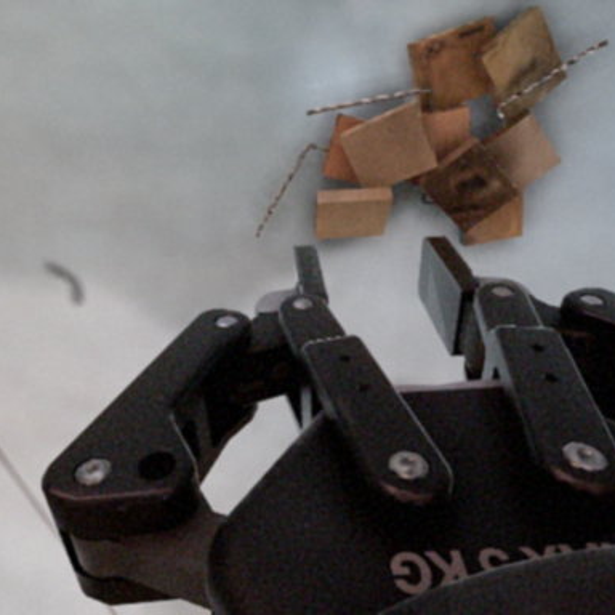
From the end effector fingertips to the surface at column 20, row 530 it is 27.0 cm.
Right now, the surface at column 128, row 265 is 10.8 cm from the gripper tips.
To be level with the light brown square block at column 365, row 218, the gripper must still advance 3.9 cm.
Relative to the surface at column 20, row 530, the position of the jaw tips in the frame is higher.
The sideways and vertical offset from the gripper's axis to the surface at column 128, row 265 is 9.2 cm left and 2.2 cm down.
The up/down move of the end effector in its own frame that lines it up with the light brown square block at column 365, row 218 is 0.3 cm up.
